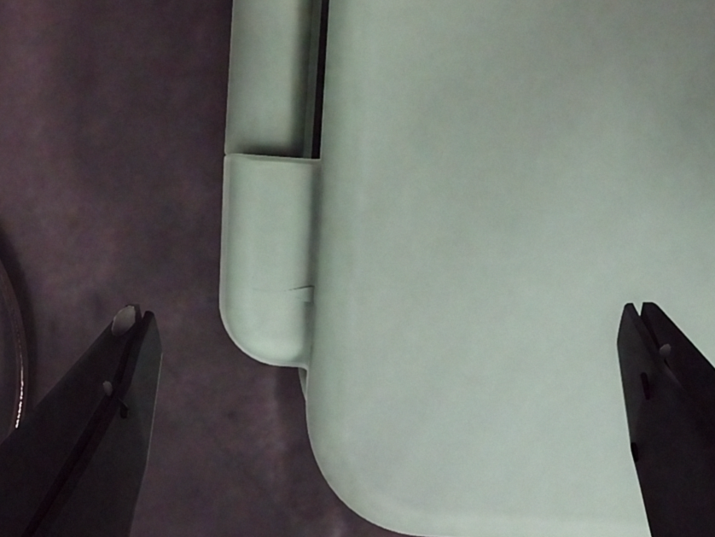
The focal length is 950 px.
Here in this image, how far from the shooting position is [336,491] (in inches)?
8.79

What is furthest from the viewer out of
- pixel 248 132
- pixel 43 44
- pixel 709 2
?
pixel 43 44

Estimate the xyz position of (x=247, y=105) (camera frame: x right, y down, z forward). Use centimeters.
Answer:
(-2.6, -3.9, 22.8)

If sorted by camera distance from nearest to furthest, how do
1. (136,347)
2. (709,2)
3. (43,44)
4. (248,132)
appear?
1. (136,347)
2. (709,2)
3. (248,132)
4. (43,44)

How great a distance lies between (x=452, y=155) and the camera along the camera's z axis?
211 mm

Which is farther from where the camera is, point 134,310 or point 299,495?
point 299,495

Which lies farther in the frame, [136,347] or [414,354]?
[414,354]

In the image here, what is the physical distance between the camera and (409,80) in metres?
0.210

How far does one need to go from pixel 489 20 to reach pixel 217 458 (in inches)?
6.75

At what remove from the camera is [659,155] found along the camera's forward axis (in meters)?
0.209

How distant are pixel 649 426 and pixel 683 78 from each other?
0.377 feet

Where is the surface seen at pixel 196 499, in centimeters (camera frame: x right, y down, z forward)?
(-5.3, 7.6, 31.0)

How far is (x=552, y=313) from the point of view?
21.2cm

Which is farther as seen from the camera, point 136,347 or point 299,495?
point 299,495

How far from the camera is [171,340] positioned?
306mm

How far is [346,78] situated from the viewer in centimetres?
21.2

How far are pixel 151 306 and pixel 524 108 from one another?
0.488ft

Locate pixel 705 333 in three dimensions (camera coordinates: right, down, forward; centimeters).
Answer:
(7.9, 1.5, 21.1)

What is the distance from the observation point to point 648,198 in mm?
209

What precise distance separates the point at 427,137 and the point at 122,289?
0.136 m

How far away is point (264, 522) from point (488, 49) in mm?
177

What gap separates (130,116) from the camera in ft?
0.985

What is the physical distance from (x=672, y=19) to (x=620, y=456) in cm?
9.8
